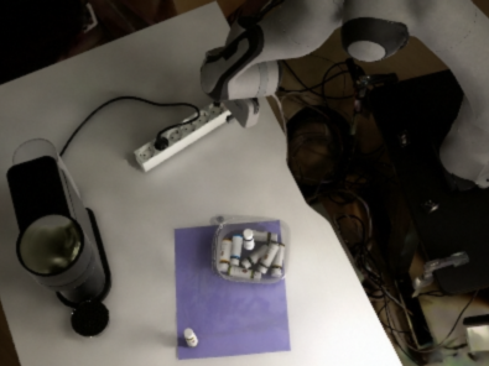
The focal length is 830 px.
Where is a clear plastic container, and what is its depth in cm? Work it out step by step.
Pixel: (275, 266)
Edges: (209, 247), (289, 250)
Apparent span = √((289 - 209)² + (250 - 247)²) = 80 px
Actual span ≈ 18.6 cm
Distance = focal length · actual span / apparent span = 830 · 18.6 / 80 = 193.0 cm
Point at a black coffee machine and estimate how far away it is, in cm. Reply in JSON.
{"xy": [73, 247], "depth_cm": 168.1}
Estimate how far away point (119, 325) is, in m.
1.94
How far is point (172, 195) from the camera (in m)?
2.05
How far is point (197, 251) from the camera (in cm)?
198.8
